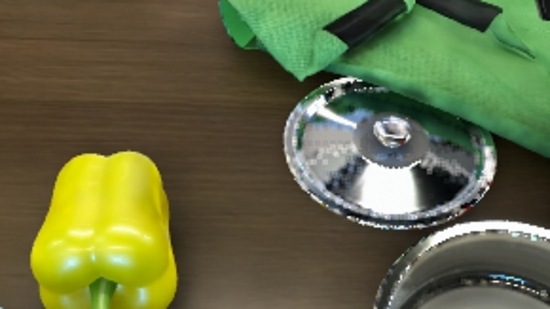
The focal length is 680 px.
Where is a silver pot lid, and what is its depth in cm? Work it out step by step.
Location: (389, 179)
Opposite edges: (286, 123), (481, 197)
Span in the image = sqrt((481 - 286)**2 + (197 - 123)**2) = 209 px
Real span ~ 9.5 cm
Depth = focal length * real span / span in the image = 680 * 9.5 / 209 = 30.9 cm
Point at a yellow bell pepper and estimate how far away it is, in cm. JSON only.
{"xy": [84, 245], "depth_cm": 21.4}
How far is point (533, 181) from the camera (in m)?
0.31
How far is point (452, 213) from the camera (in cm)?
28.8
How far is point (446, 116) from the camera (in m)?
0.33
